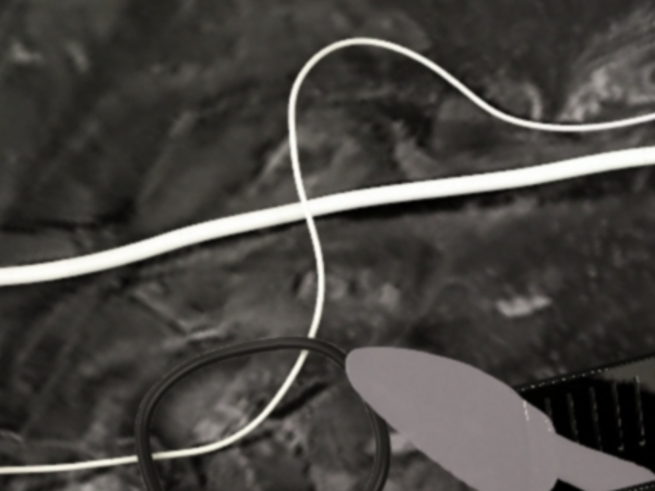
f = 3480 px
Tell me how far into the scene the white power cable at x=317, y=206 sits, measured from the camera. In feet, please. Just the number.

5.5

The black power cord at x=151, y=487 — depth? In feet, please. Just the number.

5.3

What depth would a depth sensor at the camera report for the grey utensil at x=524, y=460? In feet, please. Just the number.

4.9

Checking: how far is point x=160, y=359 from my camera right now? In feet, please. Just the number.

5.4

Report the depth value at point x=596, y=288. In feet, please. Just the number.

5.4

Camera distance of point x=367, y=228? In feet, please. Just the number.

5.5

